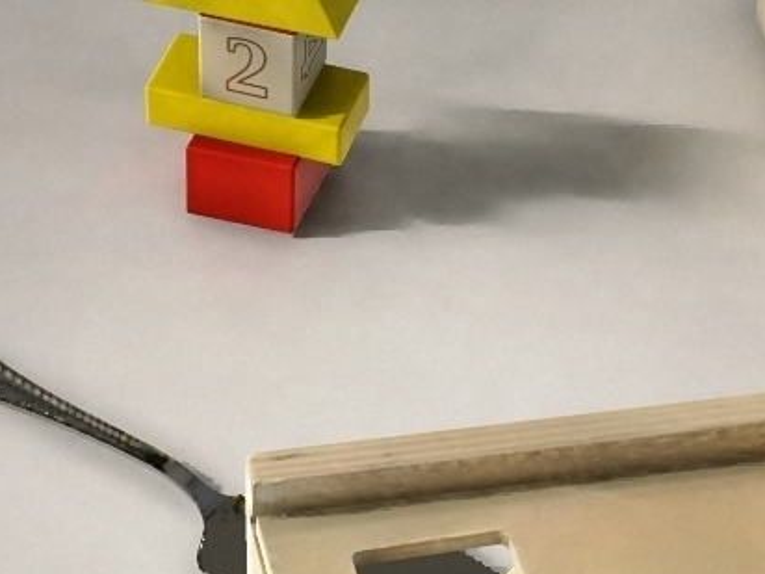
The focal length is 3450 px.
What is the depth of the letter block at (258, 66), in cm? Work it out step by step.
Physical size ≈ 3.5 cm
Endpoints: (198, 55), (315, 78)
Apparent size = √((315 − 198)² + (78 − 55)²) = 119 px
Depth = focal length × physical size / apparent size = 3450 × 3.5 / 119 = 101.5 cm
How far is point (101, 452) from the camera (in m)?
0.957
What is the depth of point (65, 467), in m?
0.952
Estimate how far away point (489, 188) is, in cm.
105.0
